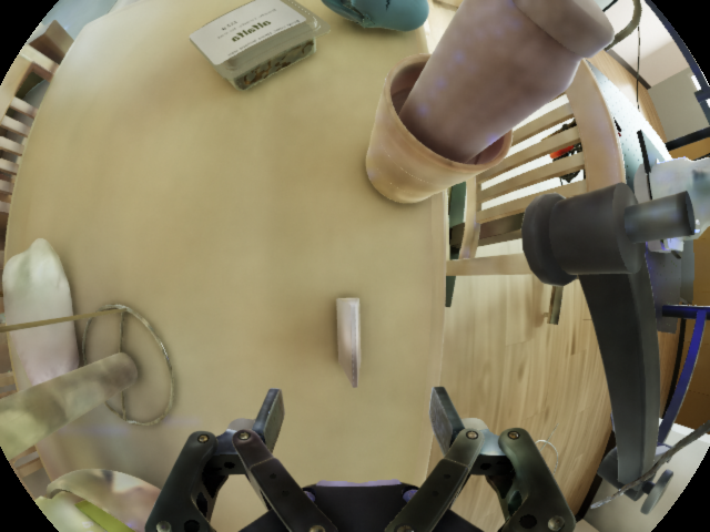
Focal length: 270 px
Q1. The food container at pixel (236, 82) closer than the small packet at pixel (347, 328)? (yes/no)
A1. No.

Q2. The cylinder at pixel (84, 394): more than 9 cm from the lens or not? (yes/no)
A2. Yes.

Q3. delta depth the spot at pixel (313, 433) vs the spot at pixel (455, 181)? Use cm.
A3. Approx. 7.7 cm.

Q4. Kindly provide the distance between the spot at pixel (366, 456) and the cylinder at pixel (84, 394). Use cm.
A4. Approx. 31.1 cm.

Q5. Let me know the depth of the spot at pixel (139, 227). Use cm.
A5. Approx. 24.9 cm.

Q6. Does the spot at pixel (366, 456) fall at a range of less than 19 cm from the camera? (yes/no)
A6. No.

